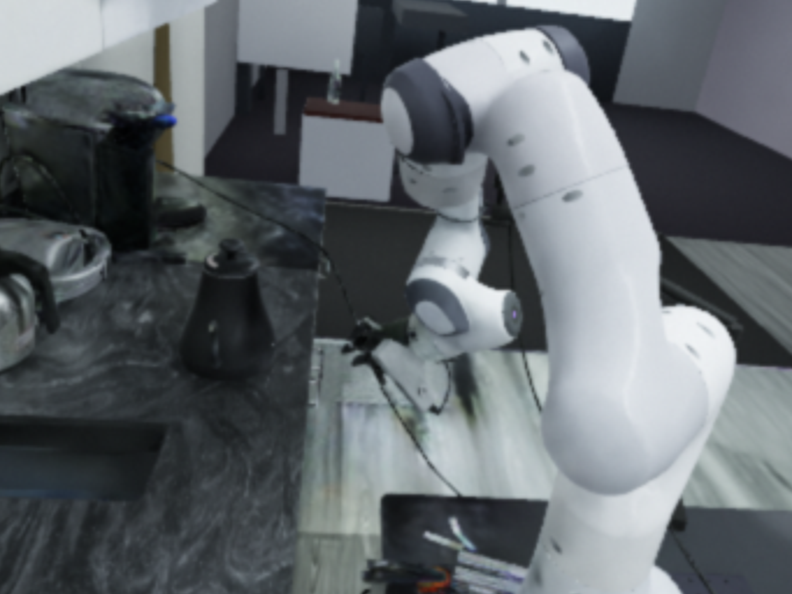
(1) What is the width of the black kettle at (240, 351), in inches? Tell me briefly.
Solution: 5 inches
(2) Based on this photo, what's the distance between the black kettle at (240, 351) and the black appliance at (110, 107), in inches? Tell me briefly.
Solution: approx 23 inches
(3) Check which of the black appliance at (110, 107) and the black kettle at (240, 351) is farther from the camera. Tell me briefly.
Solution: The black appliance, by depth.
